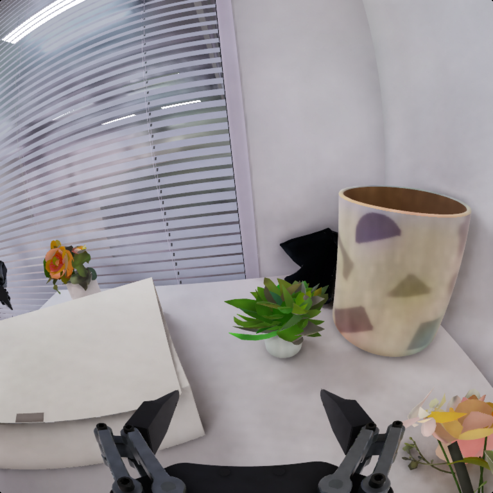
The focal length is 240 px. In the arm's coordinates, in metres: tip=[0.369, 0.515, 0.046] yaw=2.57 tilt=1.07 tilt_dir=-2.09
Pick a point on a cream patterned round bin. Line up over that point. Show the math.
Cream patterned round bin: at (389, 313)
Going straight down, the gripper lands at: (257, 435)
Offset right in the image ≈ 0.160 m
Offset up in the image ≈ 0.083 m
Image right, in the arm's axes = (cos(yaw), sin(yaw)) = (cos(2.57), sin(2.57)) = (-0.841, 0.541)
Image up, in the arm's axes = (-sin(yaw), cos(yaw)) = (-0.541, -0.841)
Move = offset right × image right + offset up × image up = 0.160 × (-0.841, 0.541) + 0.083 × (-0.541, -0.841) = (-0.179, 0.017) m
Target = tip + move = (0.369, 0.515) + (-0.179, 0.017) = (0.190, 0.532) m
Length of the move = √((-0.179)² + 0.017²) = 0.180 m
Already lined up (within 0.02 m)? 0.180 ≥ 0.02, so no
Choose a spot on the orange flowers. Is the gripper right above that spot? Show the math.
Orange flowers: at (57, 259)
Going straight down, the gripper lands at: (257, 435)
Offset right in the image ≈ -0.364 m
Offset up in the image ≈ 0.226 m
Image right, in the arm's axes = (cos(yaw), sin(yaw)) = (cos(2.57), sin(2.57)) = (-0.841, 0.541)
Image up, in the arm's axes = (-sin(yaw), cos(yaw)) = (-0.541, -0.841)
Move = offset right × image right + offset up × image up = -0.364 × (-0.841, 0.541) + 0.226 × (-0.541, -0.841) = (0.184, -0.387) m
Target = tip + move = (0.369, 0.515) + (0.184, -0.387) = (0.553, 0.128) m
Length of the move = √(0.184² + (-0.387)²) = 0.429 m
Lined up (within 0.02 m)? 0.429 ≥ 0.02, so no
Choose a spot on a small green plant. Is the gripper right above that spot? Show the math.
Small green plant: at (276, 309)
Going straight down, the gripper lands at: (257, 435)
Offset right in the image ≈ 0.032 m
Offset up in the image ≈ 0.119 m
Image right, in the arm's axes = (cos(yaw), sin(yaw)) = (cos(2.57), sin(2.57)) = (-0.841, 0.541)
Image up, in the arm's axes = (-sin(yaw), cos(yaw)) = (-0.541, -0.841)
Move = offset right × image right + offset up × image up = 0.032 × (-0.841, 0.541) + 0.119 × (-0.541, -0.841) = (-0.091, -0.083) m
Target = tip + move = (0.369, 0.515) + (-0.091, -0.083) = (0.278, 0.432) m
Length of the move = √((-0.091)² + (-0.083)²) = 0.123 m
Lined up (within 0.02 m)? 0.123 ≥ 0.02, so no
